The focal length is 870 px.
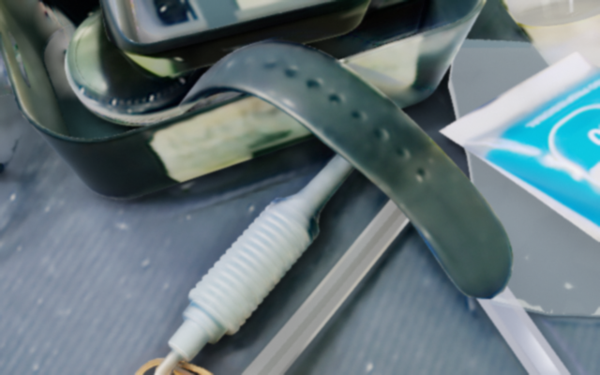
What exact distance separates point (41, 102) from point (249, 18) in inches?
2.56

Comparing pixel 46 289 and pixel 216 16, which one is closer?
pixel 46 289

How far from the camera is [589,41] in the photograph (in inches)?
11.49

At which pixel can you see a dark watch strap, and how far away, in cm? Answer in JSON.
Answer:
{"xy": [353, 135], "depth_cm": 20.7}

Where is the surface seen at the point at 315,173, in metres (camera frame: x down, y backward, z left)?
(-0.004, -0.258, -0.005)

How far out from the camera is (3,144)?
0.859 feet

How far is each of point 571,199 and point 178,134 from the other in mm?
106

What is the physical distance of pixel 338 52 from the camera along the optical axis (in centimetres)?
27.5

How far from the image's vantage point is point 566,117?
0.834ft

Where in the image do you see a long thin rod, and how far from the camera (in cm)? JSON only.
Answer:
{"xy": [292, 347], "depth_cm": 21.7}

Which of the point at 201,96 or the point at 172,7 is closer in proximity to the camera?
the point at 201,96

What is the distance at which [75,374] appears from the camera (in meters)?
0.224

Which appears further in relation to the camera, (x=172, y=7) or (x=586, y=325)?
(x=172, y=7)

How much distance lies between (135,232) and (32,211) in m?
0.031

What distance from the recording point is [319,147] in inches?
10.37

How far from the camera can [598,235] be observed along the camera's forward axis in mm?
230

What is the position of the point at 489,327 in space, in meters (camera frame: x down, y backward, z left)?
(0.038, -0.233, -0.051)

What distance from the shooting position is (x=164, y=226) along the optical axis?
0.248 meters

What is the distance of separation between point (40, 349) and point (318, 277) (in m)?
0.076
